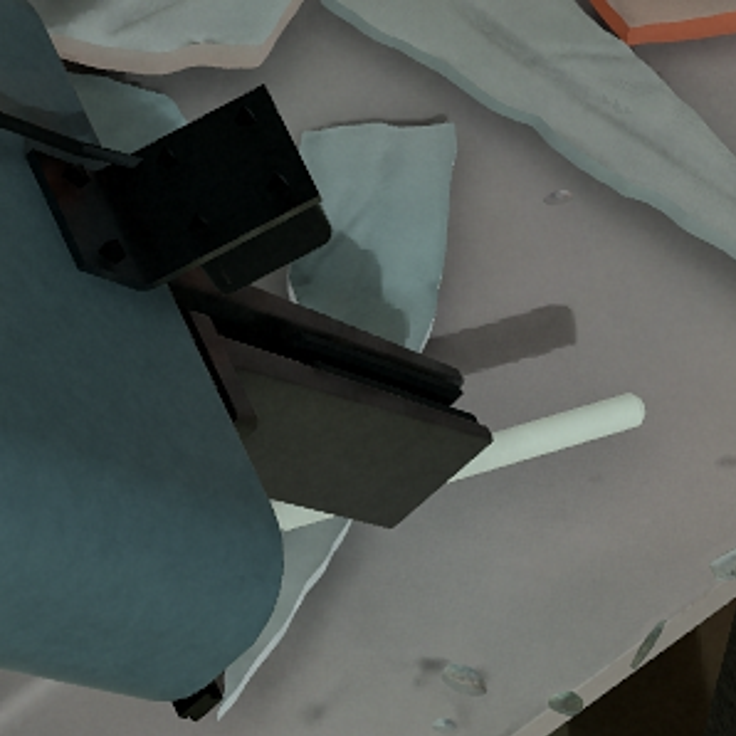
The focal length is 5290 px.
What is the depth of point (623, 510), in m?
1.115
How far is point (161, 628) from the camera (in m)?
0.913
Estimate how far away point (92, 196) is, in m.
0.950
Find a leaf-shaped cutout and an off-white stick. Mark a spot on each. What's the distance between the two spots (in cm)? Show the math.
Leaf-shaped cutout: at (638, 119), depth ≈ 114.6 cm
Off-white stick: at (589, 418), depth ≈ 107.2 cm
Difference in the image plane ≈ 6.7 cm
Depth difference = 114.6 - 107.2 = 7.4 cm
Distance = √(difference in the image plane² + depth difference²) = √(6.7² + 7.4²) = 10.0 cm
